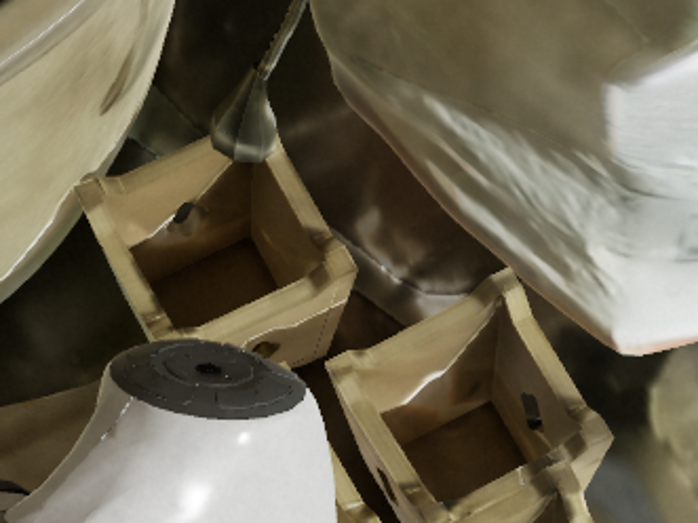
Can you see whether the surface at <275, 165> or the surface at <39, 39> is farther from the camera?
surface at <275, 165>
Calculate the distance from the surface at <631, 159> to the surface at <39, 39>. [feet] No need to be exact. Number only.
1
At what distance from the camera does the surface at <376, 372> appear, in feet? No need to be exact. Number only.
7
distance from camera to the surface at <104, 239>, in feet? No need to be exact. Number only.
7
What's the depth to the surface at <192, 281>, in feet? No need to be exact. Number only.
8
